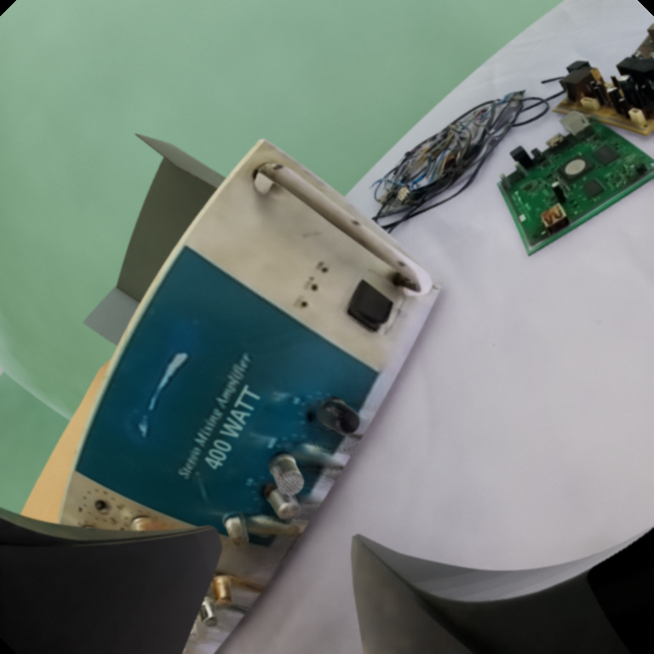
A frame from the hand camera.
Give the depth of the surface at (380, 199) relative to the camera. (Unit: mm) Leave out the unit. 382
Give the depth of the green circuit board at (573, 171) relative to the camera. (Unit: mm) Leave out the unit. 131
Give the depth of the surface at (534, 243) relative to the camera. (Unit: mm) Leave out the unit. 141
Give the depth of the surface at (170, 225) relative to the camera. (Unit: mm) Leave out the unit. 530
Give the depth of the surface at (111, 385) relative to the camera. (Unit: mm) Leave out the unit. 120
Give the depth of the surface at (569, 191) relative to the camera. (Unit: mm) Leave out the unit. 130
